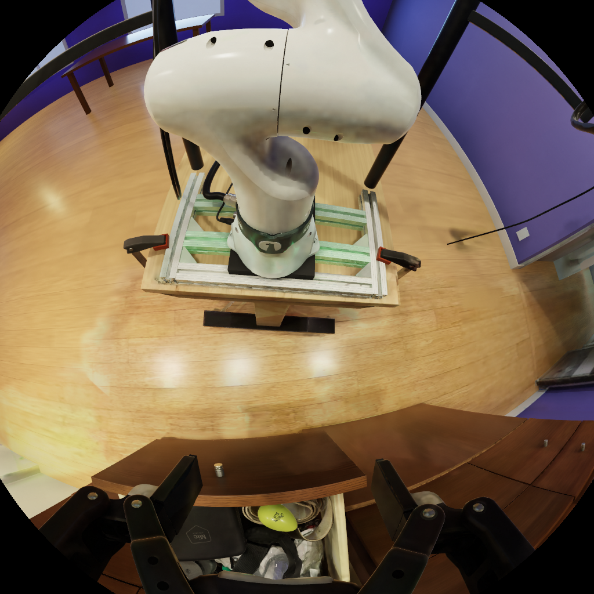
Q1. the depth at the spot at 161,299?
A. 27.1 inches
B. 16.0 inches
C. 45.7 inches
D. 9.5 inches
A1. C. 45.7 inches

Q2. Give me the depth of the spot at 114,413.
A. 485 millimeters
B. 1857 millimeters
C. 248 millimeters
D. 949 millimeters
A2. D. 949 millimeters

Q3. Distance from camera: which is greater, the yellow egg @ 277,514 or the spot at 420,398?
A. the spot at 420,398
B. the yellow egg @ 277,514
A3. A. the spot at 420,398

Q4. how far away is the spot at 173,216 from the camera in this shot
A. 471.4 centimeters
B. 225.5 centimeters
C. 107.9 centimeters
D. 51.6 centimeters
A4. D. 51.6 centimeters

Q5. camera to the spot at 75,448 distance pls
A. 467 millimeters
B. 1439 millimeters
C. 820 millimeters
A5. C. 820 millimeters

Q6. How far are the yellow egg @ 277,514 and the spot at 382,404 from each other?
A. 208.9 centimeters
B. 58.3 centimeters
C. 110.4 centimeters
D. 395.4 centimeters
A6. C. 110.4 centimeters

